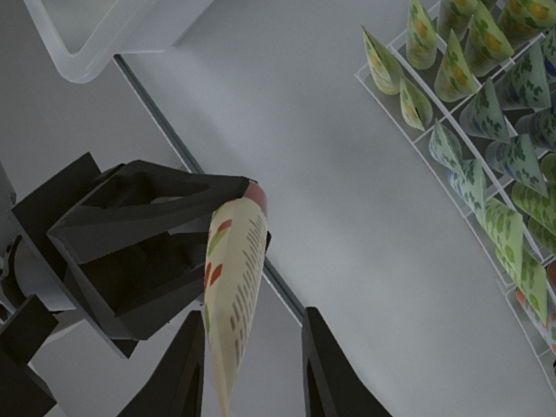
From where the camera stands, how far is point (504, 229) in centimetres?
18.5

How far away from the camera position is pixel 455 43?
16.4cm

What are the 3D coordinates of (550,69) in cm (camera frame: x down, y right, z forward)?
(-8.9, 17.7, 17.3)

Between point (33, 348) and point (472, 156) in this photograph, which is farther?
point (472, 156)

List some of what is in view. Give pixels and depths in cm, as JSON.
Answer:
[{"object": "lemon tube", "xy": [452, 7], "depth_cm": 18.0}, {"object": "green floral tube", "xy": [513, 156], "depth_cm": 18.0}, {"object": "strawberry print cream tube", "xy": [233, 322], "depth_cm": 7.9}, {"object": "small pale green tube", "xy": [507, 223], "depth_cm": 18.0}]

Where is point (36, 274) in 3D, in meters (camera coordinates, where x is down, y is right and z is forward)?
(0.037, -0.133, 0.164)

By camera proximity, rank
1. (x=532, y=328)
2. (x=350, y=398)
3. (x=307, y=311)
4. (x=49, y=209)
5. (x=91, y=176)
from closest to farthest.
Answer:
1. (x=350, y=398)
2. (x=307, y=311)
3. (x=49, y=209)
4. (x=91, y=176)
5. (x=532, y=328)

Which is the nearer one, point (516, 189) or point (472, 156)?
point (516, 189)

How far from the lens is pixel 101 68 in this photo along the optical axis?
239 mm

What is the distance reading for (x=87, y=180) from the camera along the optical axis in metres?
0.18

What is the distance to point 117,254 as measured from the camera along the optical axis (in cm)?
18.9

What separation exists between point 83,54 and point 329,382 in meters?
0.28

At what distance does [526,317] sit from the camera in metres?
0.26

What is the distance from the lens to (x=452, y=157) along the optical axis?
0.18m

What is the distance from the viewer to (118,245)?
0.446 feet

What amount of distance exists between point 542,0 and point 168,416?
24.3 cm

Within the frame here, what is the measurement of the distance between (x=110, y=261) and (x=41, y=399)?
7.4 cm

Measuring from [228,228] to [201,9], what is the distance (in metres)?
0.30
